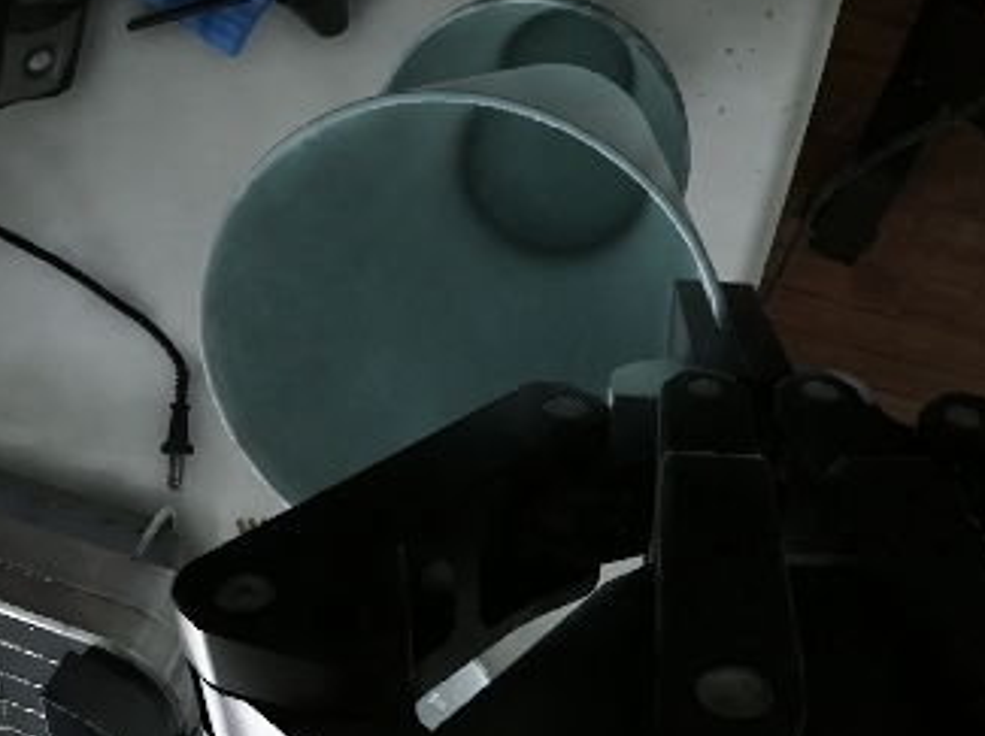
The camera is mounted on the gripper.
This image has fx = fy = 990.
How much should the claw move across and up or down to aim at the black coffee scoop at (325, 1) in meters?
Answer:
left 0.12 m, up 0.03 m
how much further does the gripper need to advance to be level with the black coffee scoop at (325, 1)
Report lengths in meters.
Answer:
0.23 m
What three-part shift, in the hand's frame, reaches the power cord at (180, 425) in meters?
Answer:
left 0.21 m, down 0.18 m, forward 0.25 m
